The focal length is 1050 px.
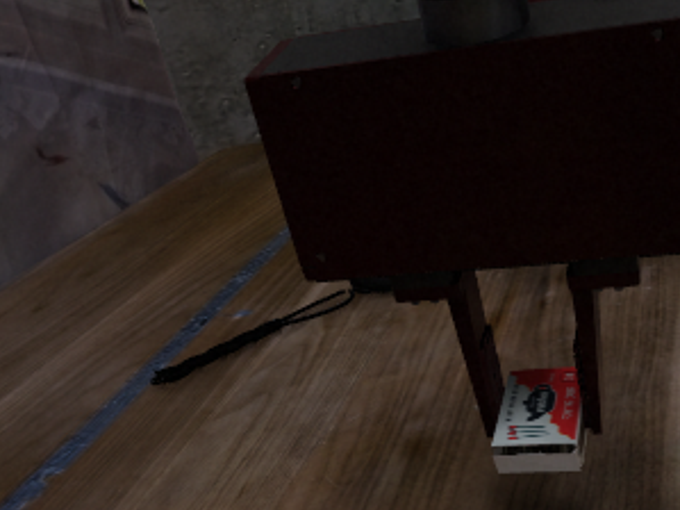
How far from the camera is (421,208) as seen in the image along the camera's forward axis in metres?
0.382

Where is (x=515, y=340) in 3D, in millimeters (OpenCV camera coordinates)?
(111, 54, 658)

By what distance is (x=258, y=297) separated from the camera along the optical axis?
2.759ft

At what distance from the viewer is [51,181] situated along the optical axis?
3.611ft

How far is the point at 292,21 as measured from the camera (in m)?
1.399

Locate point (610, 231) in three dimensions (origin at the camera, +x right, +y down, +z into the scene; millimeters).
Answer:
(96, -8, 366)

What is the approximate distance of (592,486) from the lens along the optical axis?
47.8cm

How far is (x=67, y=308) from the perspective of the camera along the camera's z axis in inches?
35.93

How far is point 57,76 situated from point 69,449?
0.582 meters

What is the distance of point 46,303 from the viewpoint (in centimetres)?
93.7

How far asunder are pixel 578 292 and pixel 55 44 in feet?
2.847

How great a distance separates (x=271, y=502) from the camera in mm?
528

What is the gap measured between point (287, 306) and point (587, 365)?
0.422 m

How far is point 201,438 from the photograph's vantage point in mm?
616

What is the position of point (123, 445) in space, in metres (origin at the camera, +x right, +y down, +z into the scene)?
(-0.128, 0.113, 0.629)
